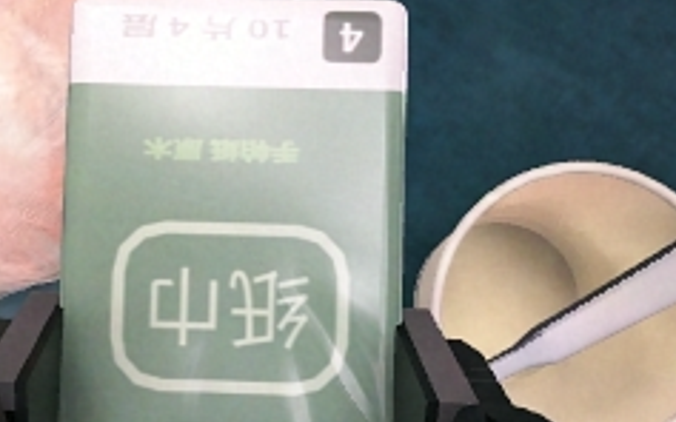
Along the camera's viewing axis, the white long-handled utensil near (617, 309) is 235 millimetres out.
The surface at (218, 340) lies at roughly 142 millimetres from the camera.
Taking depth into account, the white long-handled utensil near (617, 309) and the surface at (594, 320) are 6 millimetres apart.
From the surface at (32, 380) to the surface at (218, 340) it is 32 millimetres.
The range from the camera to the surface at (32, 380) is 119 millimetres.
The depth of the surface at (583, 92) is 335 millimetres.
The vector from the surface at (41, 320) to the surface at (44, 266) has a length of 125 millimetres.
